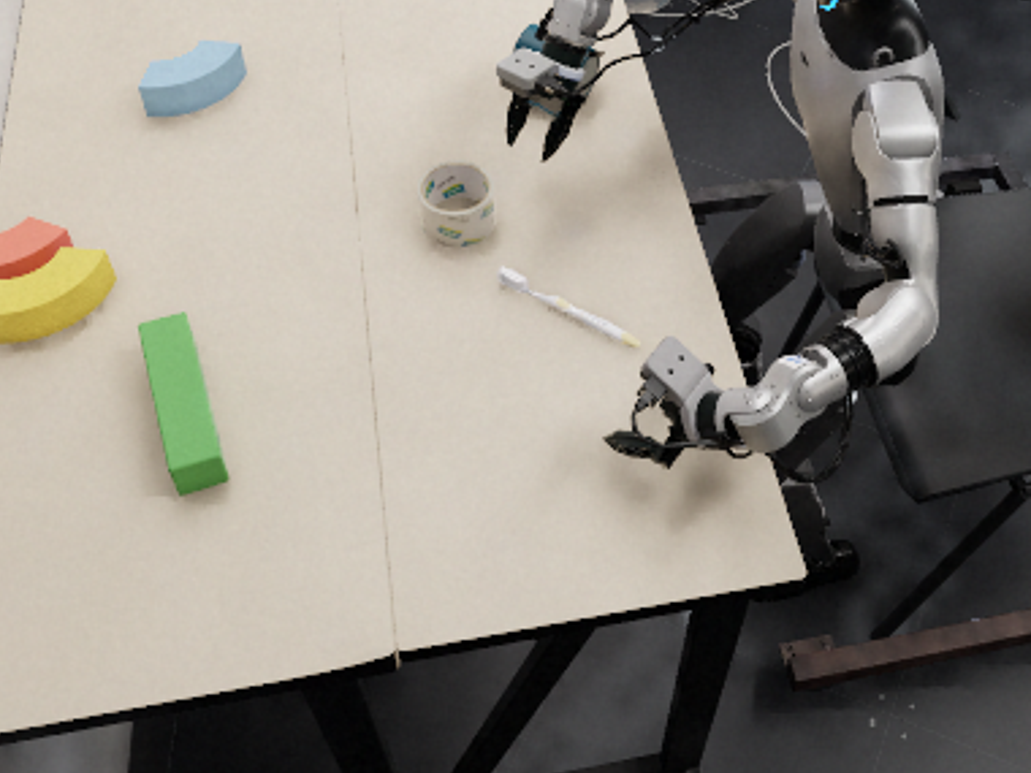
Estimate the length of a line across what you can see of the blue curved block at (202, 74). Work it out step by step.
True span ~ 13.4 cm
Opposite edges: (141, 95), (244, 61)
Apparent span = sqrt((244 - 141)**2 + (95 - 61)**2) = 108 px
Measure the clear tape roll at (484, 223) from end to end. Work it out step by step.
True span ~ 10.5 cm
Opposite edges: (457, 160), (457, 246)
Apparent span = 246 - 160 = 86 px
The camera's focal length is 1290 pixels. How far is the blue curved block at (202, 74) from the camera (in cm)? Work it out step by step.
Distance = focal length * true span / apparent span = 1290 * 13.4 / 108 = 160.1 cm
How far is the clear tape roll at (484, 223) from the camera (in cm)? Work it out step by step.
Distance = focal length * true span / apparent span = 1290 * 10.5 / 86 = 157.5 cm
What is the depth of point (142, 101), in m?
1.639
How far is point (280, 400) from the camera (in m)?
1.360
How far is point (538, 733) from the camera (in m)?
1.934
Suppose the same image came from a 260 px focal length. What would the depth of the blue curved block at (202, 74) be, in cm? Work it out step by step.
Distance = focal length * true span / apparent span = 260 * 13.4 / 108 = 32.3 cm
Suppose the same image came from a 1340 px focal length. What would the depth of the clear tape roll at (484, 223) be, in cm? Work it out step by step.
Distance = focal length * true span / apparent span = 1340 * 10.5 / 86 = 163.6 cm
